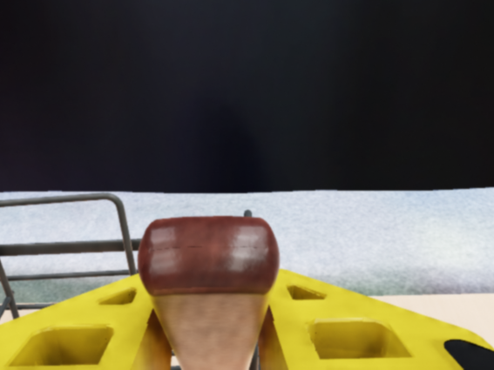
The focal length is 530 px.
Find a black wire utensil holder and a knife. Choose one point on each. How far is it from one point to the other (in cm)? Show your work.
Black wire utensil holder: at (107, 245), depth ≈ 20.8 cm
Knife: at (209, 305), depth ≈ 6.1 cm
Difference in the image plane ≈ 4.6 cm
Depth difference = 20.8 - 6.1 = 14.7 cm
Straight-line distance = √(difference in the image plane² + depth difference²) = √(4.6² + 14.7²) = 15.4 cm
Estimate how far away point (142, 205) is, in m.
1.529
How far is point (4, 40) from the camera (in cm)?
113.5
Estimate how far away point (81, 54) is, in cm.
112.7
